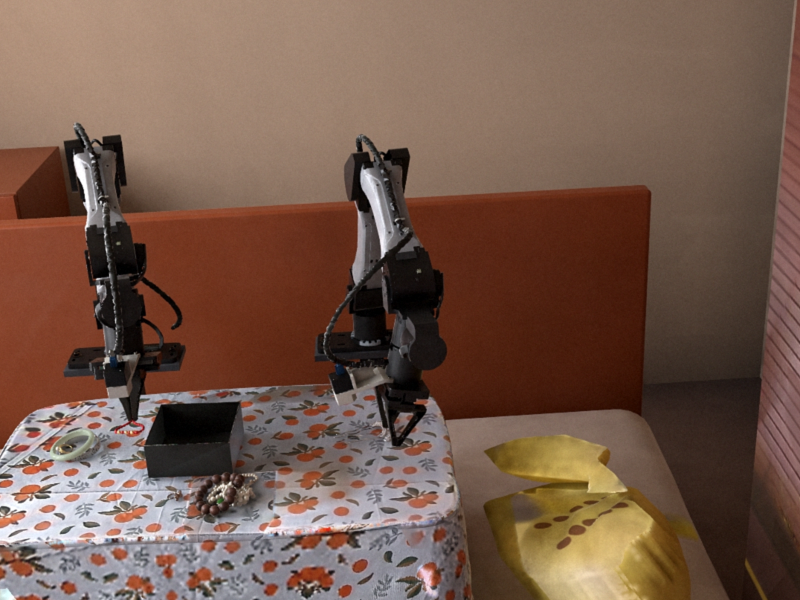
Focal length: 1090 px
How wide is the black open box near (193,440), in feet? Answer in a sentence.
The span of the black open box near (193,440) from edge to edge is 0.5 feet.
